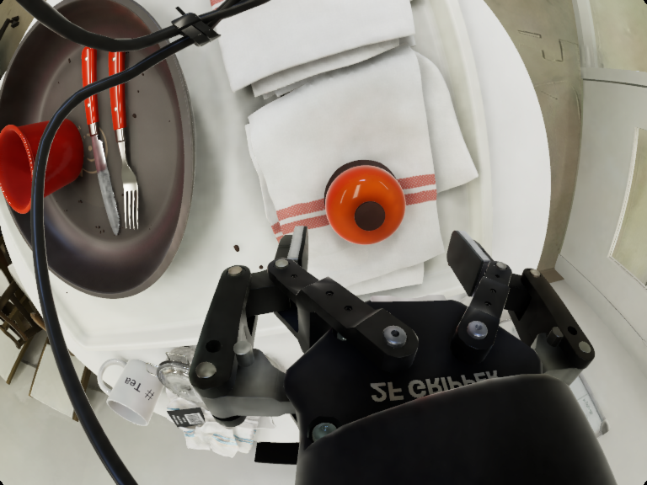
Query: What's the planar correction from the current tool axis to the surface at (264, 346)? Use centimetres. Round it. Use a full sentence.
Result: The alignment correction needed for the surface at (264, 346) in the gripper frame is 11 centimetres to the left and 21 centimetres down.
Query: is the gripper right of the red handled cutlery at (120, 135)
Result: Yep
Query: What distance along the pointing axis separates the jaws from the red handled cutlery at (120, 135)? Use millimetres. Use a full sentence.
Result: The forward offset of the red handled cutlery at (120, 135) from the gripper's fingertips along the gripper's pointing direction is 71 millimetres.
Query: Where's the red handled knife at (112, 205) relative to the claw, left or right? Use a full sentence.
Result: To line up with the red handled knife at (112, 205), the gripper must shift left.
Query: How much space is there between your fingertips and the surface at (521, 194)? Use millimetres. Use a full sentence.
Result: Distance from the claw tips to the surface at (521, 194) is estimated at 205 millimetres.
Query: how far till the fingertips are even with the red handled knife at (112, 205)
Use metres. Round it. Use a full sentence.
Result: Measured along the approach axis, the fingertips are short of the red handled knife at (112, 205) by 0.07 metres.
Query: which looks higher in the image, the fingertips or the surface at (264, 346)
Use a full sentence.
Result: The fingertips are higher in the image.
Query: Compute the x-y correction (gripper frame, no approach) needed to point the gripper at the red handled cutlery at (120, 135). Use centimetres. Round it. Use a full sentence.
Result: To line the gripper up with the red handled cutlery at (120, 135) in its own frame, it should move 23 centimetres to the left and 7 centimetres up.
